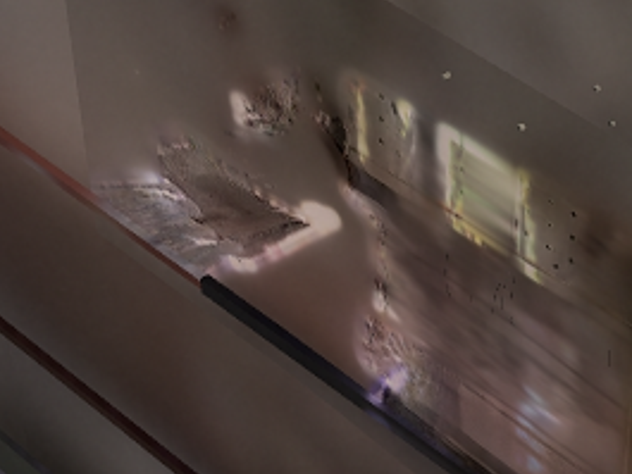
Q1. Can you tell if the surface at (x=34, y=217) is more than 500 centimetres away from the camera?
A1. Nope

Q2. Checking: how far is the surface at (x=327, y=408) from my camera right now? Round it. Don't use digits.
A2. Two hundred sixty-one centimetres

Q3. i need the depth for the surface at (x=34, y=172)
Round it. Don't use digits.
A3. Two hundred ninety-one centimetres

Q4. Depth estimate for the surface at (x=65, y=120), please. Round it. Don't use digits.
A4. Two hundred seventy-six centimetres

